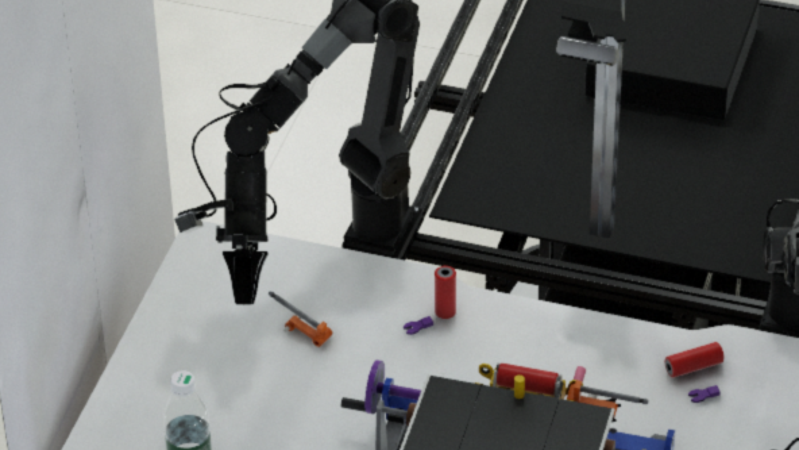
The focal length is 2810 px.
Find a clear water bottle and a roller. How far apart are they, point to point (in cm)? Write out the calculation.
Clear water bottle: at (184, 441), depth ~ 362.3 cm
Roller: at (443, 279), depth ~ 385.5 cm
Offset in the image plane ~ 40.4 cm
Depth offset = 385.5 - 362.3 = 23.2 cm
Total distance = sqrt(offset in the image plane**2 + depth offset**2) = sqrt(40.4**2 + 23.2**2) = 46.6 cm
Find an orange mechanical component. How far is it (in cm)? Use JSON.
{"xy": [292, 325], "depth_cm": 389.3}
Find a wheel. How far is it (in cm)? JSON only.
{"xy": [374, 383], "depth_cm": 368.3}
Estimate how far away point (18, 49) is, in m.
3.431
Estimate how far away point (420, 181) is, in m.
5.261
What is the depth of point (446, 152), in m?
4.237
